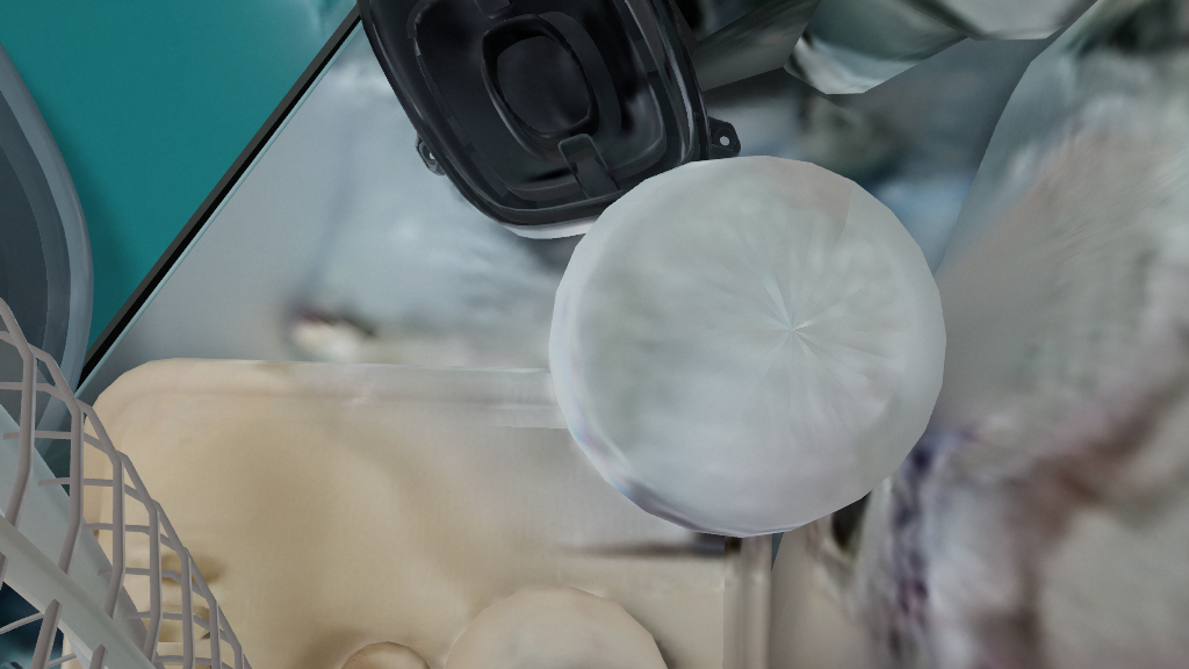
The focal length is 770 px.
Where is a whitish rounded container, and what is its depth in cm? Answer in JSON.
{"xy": [763, 294], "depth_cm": 17.4}
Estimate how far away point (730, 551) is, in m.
0.276
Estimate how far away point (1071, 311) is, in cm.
23.2
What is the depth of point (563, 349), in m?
0.204
